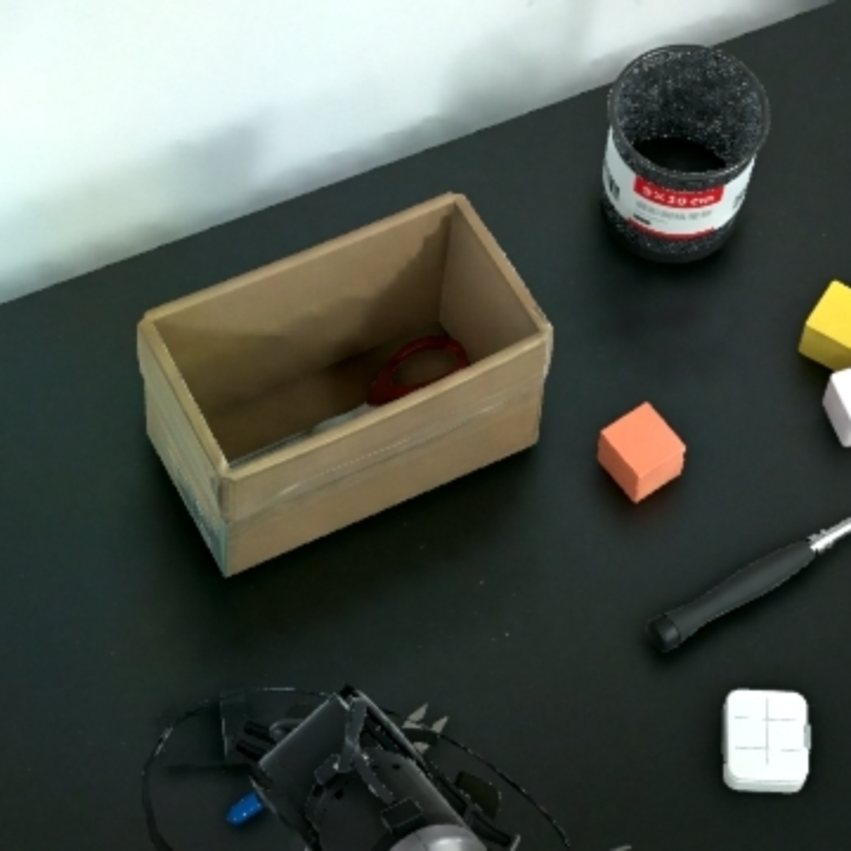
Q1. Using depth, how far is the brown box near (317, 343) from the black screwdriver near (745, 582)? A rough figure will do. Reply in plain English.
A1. Around 1 ft, point to point.

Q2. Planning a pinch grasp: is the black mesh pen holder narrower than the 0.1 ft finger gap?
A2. No.

